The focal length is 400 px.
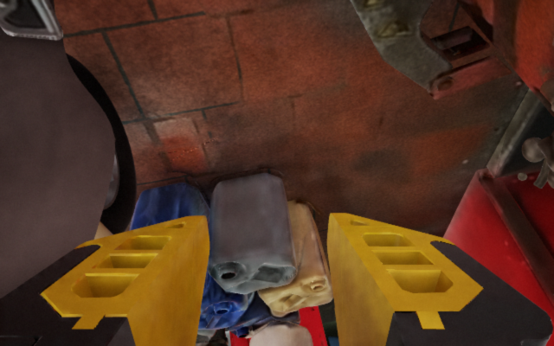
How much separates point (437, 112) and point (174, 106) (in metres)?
0.889

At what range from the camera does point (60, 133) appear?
520 mm

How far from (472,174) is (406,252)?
74.05 inches

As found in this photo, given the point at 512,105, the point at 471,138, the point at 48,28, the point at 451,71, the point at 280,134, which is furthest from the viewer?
the point at 471,138

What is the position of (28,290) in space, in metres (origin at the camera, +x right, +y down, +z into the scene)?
(-0.047, 0.022, 0.075)

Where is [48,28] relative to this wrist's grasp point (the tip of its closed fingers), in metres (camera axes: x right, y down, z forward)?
(-0.320, -0.223, 0.437)

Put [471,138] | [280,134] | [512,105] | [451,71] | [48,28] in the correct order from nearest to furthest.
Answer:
[48,28] → [451,71] → [280,134] → [512,105] → [471,138]

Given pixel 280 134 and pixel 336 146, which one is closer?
pixel 280 134

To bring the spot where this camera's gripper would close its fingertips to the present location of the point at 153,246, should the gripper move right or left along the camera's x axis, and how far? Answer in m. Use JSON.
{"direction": "left", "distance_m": 0.030}

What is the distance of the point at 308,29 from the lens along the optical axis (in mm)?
1049

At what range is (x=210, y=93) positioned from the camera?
3.802ft

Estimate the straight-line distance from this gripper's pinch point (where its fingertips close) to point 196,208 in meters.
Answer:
1.317

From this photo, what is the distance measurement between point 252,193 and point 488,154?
1.013m

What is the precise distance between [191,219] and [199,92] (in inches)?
42.23

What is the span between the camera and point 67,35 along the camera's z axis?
0.944 m

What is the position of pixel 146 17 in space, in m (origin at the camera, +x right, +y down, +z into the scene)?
(-0.305, -0.363, 0.945)

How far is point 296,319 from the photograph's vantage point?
67.65 inches

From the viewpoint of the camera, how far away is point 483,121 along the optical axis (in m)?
1.493

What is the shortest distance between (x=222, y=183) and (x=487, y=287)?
1.408m

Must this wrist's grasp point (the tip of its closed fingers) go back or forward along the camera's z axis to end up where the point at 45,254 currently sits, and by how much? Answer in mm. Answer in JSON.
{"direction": "forward", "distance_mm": 294}

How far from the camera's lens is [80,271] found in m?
0.084

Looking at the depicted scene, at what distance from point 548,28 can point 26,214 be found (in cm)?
74.7

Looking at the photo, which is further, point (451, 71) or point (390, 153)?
point (390, 153)

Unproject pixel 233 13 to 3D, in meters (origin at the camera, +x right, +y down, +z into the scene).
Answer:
(-0.106, -0.386, 0.975)

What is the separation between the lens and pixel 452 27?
1.125m

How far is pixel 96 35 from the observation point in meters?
0.956

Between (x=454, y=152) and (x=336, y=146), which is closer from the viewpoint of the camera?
(x=336, y=146)
